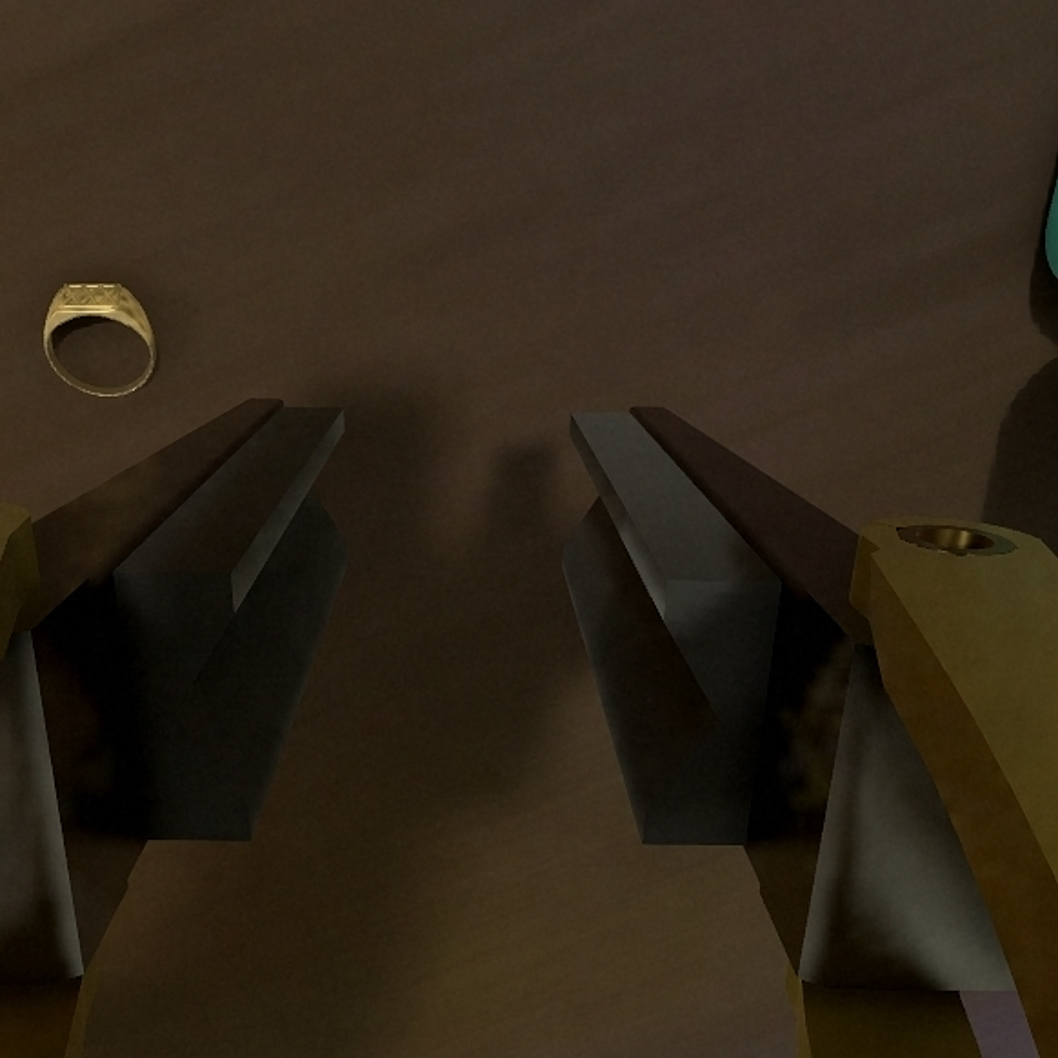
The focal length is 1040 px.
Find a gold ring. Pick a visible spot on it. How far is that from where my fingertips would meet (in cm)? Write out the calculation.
Where the fingertips would meet: at (456, 490), depth ~ 13.2 cm
Gold ring: at (111, 295), depth ~ 18.5 cm
Forward = object depth - fingertip depth = 18.5 - 13.2 = 5.3 cm
Right of the fingertips ~ -6.3 cm
Down from the fingertips ~ -4.4 cm
Distance = sqrt(forward**2 + right**2 + down**2) = sqrt(5.3**2 + (-6.3)**2 + (-4.4)**2) = 9.3 cm
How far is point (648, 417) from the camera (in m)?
0.12
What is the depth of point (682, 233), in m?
0.20
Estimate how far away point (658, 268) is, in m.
0.20
